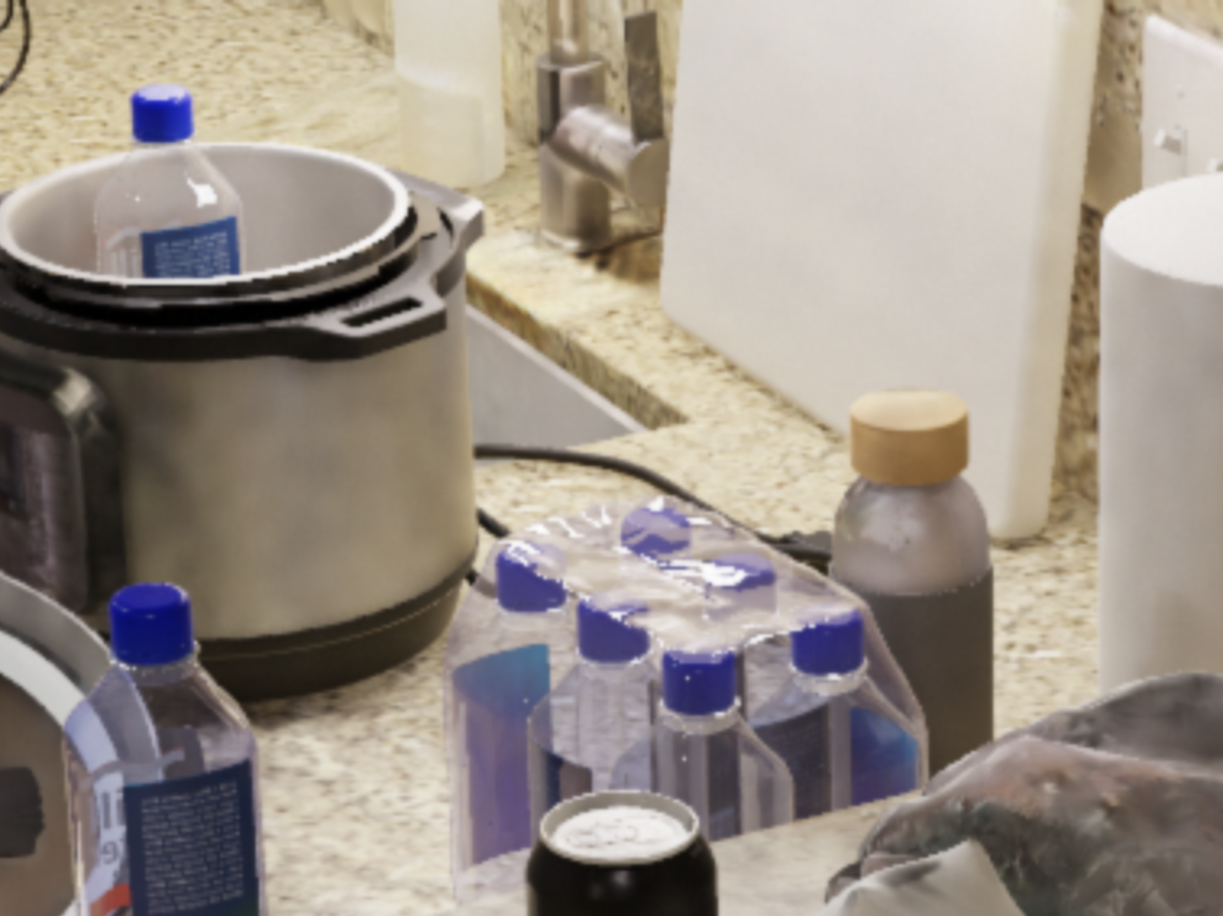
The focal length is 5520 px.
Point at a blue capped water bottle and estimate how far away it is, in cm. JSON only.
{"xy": [150, 849], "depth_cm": 194.9}
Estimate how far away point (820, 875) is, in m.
2.122
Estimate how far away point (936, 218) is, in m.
2.724
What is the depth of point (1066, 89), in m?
2.617
